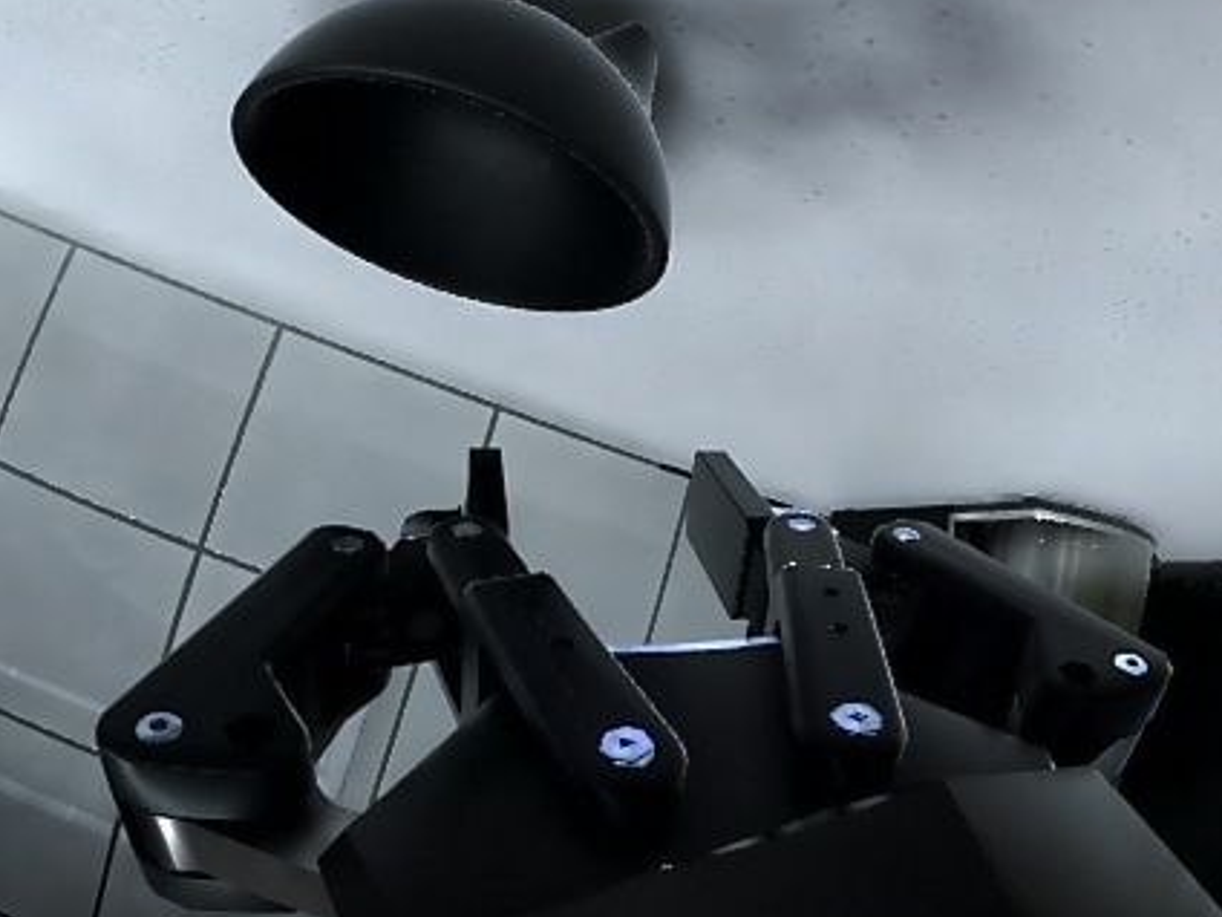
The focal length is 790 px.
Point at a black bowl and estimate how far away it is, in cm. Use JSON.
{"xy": [430, 151], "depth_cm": 25.5}
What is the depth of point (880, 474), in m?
0.539
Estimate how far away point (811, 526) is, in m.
0.125
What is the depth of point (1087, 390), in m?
0.303
